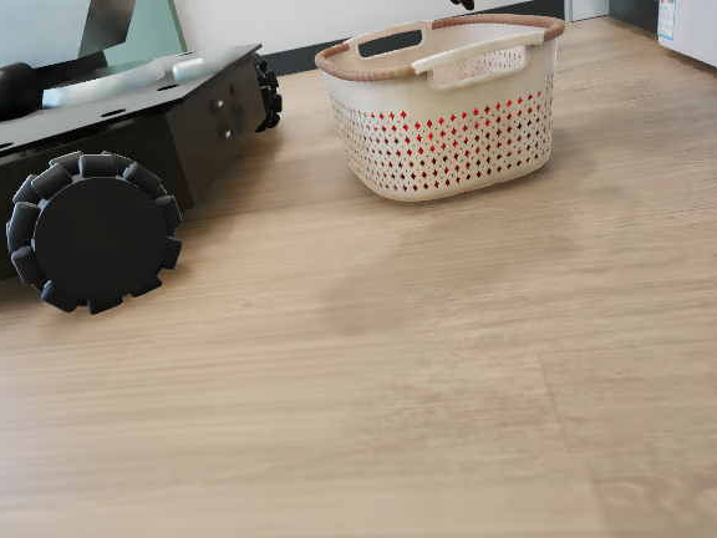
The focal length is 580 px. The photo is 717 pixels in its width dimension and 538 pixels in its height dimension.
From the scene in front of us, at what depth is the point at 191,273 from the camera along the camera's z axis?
571 mm

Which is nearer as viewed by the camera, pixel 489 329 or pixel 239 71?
pixel 489 329

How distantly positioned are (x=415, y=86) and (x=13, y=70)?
18.85 inches

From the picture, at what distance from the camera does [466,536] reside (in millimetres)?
272

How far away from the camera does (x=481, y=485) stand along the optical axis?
0.295 metres

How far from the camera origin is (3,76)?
645 mm

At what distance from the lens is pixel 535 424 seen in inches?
12.82

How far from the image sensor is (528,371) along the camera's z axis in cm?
36.4

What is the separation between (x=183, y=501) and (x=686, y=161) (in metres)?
0.560

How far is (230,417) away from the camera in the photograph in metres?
0.369

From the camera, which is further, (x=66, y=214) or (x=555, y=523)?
(x=66, y=214)

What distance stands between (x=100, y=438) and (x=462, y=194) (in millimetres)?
423

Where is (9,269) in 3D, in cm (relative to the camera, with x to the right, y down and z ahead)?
(-33.7, 0.1, 53.7)

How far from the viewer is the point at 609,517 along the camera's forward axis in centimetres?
27.0

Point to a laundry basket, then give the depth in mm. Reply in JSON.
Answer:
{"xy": [367, 82], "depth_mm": 564}

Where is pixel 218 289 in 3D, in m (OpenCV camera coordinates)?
(-0.130, 0.019, 0.530)

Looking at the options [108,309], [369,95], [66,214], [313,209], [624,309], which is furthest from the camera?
[313,209]

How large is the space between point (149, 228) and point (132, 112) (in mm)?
121
